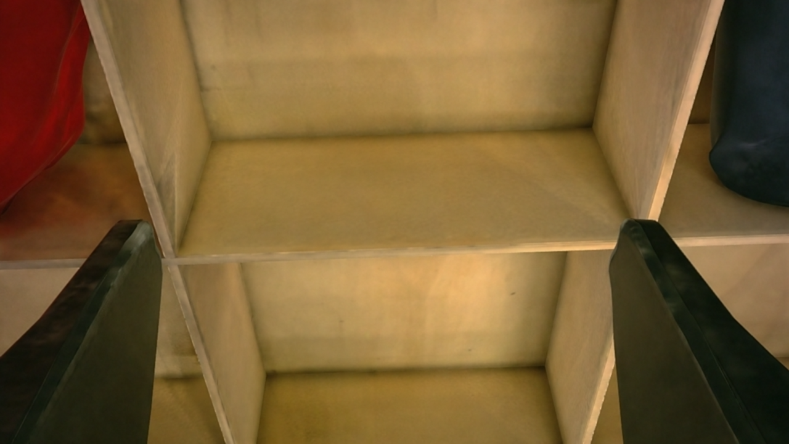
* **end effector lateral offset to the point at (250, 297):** 4.8 centimeters to the left.
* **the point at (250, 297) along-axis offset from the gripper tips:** 8.8 centimeters.
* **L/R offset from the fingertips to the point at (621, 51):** 5.6 centimeters to the right.
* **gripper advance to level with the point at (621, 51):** 7.0 centimeters.
